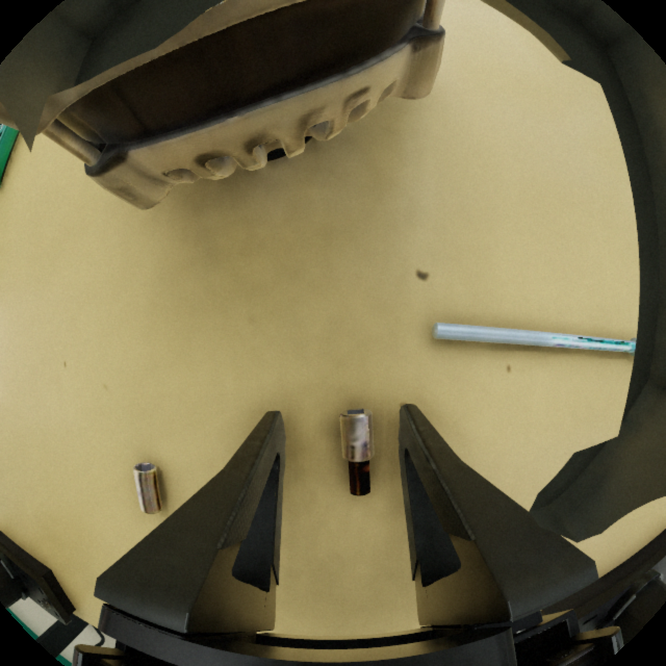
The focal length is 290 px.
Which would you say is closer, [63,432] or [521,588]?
[521,588]

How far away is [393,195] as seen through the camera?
0.116 meters

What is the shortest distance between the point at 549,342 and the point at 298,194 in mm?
129

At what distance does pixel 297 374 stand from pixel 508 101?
0.194m

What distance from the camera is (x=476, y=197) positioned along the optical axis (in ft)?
0.375

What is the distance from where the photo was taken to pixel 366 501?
0.114 meters

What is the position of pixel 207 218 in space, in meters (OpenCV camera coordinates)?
(-0.058, -0.053, 0.120)

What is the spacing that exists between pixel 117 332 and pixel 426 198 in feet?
0.529

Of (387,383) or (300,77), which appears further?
(387,383)

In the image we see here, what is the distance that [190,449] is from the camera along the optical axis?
0.118 metres

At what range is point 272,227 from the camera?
0.119 m

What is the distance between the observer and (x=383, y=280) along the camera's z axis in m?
0.116

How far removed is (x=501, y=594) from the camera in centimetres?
2.8

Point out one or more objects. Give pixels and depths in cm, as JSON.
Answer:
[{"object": "thin silver bar", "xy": [603, 344], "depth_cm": 10.2}, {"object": "silver bit socket", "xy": [359, 435], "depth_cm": 10.3}]

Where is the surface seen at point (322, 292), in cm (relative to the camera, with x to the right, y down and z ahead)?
(-0.4, -1.6, 11.7)

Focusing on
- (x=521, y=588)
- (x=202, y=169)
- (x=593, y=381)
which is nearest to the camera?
(x=521, y=588)

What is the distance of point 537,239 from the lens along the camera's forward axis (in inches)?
4.43

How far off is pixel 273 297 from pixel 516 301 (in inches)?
4.16
